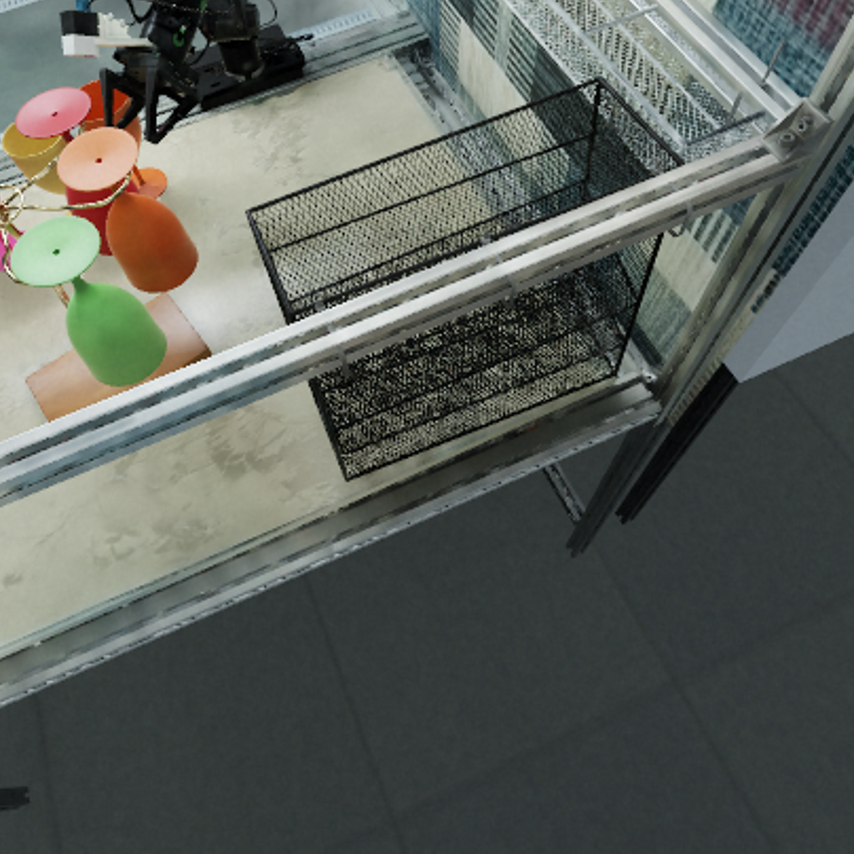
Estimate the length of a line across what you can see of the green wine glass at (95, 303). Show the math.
Physical size ≈ 17.8 cm
Edge pixels: (35, 226), (150, 373)
Apparent size = √((150 − 35)² + (373 − 226)²) = 187 px
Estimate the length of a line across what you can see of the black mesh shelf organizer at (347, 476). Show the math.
Physical size ≈ 32.7 cm
Edge pixels: (322, 420), (644, 293)
Apparent size = √((644 − 322)² + (420 − 293)²) = 346 px
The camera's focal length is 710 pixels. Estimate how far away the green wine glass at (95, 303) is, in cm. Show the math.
Depth = focal length × physical size / apparent size = 710 × 17.8 / 187 = 67.6 cm
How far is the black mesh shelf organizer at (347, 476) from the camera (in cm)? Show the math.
Depth = focal length × physical size / apparent size = 710 × 32.7 / 346 = 67.1 cm
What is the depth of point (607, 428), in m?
0.867
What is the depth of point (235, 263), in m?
1.004
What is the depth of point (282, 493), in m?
0.826
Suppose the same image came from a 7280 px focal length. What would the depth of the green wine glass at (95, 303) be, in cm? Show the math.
Depth = focal length × physical size / apparent size = 7280 × 17.8 / 187 = 693.0 cm
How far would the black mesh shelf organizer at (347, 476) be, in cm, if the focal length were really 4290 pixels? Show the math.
Depth = focal length × physical size / apparent size = 4290 × 32.7 / 346 = 405.4 cm
